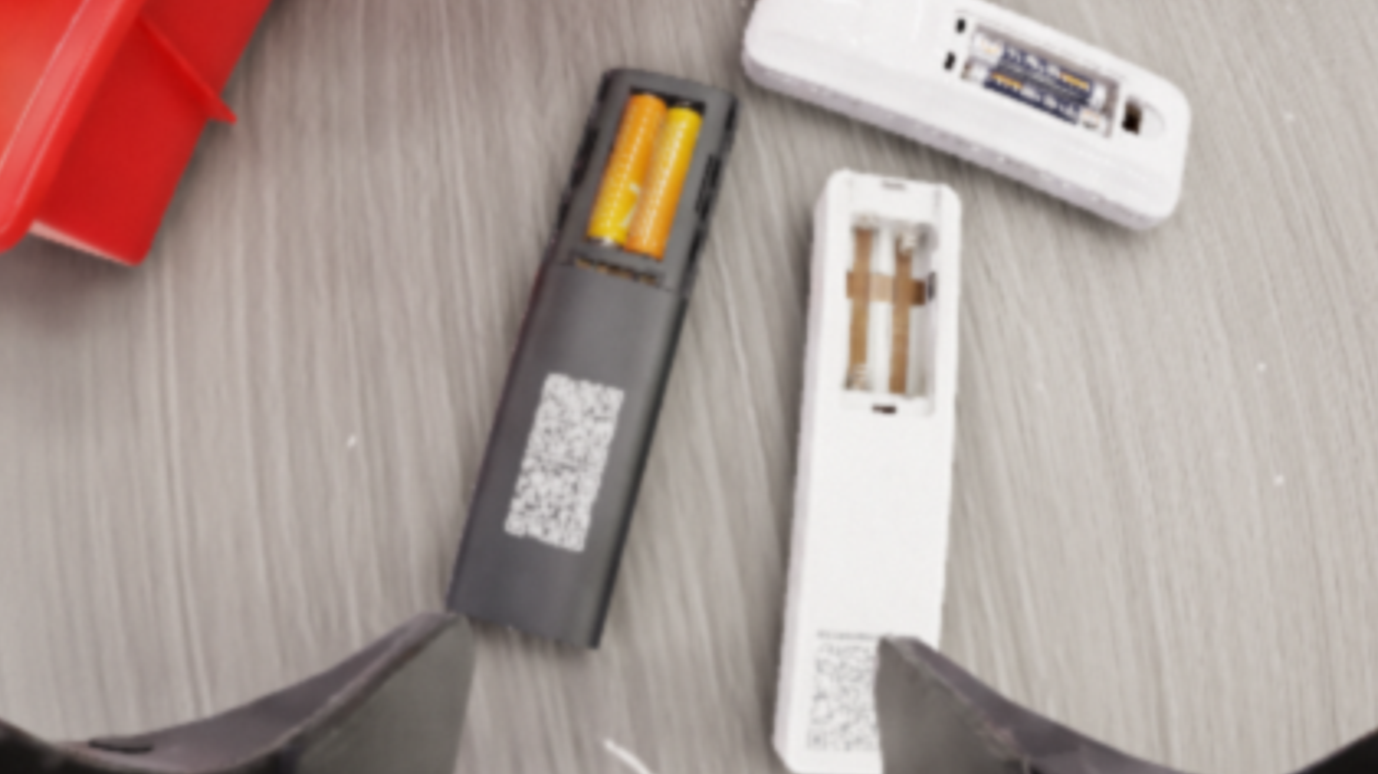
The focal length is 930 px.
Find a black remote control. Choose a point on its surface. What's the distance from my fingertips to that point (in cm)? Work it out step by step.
Where the fingertips would meet: at (671, 613), depth ≈ 14.4 cm
Black remote control: at (523, 516), depth ≈ 21.7 cm
Forward = object depth - fingertip depth = 21.7 - 14.4 = 7.3 cm
Right of the fingertips ≈ -3.8 cm
Down from the fingertips ≈ -0.8 cm
Straight-line distance = √(forward² + right² + down²) = √(7.3² + (-3.8)² + (-0.8)²) = 8.3 cm
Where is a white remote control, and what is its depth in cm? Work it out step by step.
Position in the image: (907, 385)
Edge pixels: (797, 469), (951, 481)
Apparent size = √((951 - 797)² + (481 - 469)²) = 154 px
Physical size ≈ 3.7 cm
Distance from the camera = focal length × physical size / apparent size = 930 × 3.7 / 154 = 22.3 cm
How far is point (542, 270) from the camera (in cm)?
22.9
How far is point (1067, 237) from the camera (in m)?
0.25
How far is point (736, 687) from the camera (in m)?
0.23
